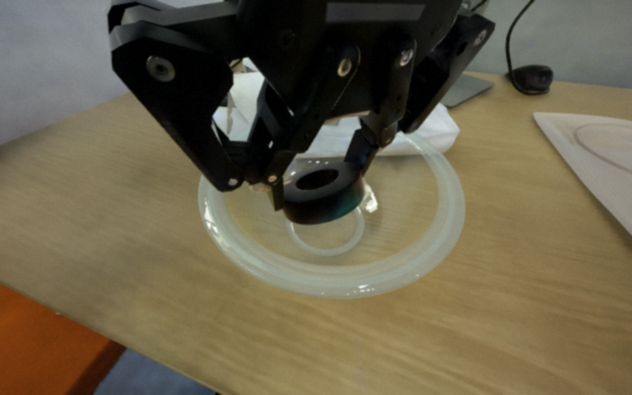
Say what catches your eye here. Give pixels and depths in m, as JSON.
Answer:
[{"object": "black computer mouse", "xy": [541, 76], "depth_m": 0.413}]

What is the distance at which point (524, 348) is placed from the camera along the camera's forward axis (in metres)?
0.13

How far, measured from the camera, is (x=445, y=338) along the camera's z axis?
134 mm

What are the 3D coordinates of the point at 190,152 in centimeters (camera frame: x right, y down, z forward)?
(-4.2, -1.5, 6.3)

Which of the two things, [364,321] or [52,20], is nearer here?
[364,321]

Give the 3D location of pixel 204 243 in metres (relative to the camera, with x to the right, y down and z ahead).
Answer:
(-0.104, 0.043, 0.178)

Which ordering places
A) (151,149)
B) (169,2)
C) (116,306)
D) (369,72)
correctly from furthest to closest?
(169,2) > (151,149) > (116,306) > (369,72)

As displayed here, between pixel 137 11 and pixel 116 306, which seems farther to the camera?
pixel 116 306

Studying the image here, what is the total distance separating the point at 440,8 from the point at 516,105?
1.621 feet

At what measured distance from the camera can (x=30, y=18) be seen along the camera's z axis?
294 mm

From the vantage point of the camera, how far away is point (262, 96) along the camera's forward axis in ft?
0.29

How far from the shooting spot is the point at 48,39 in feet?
1.03

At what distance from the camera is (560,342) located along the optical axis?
13.3 centimetres

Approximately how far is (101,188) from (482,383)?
387mm

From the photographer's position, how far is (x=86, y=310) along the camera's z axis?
141 millimetres

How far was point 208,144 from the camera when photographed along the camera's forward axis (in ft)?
0.21

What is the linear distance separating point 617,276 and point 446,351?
0.586 ft

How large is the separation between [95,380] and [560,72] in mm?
1139
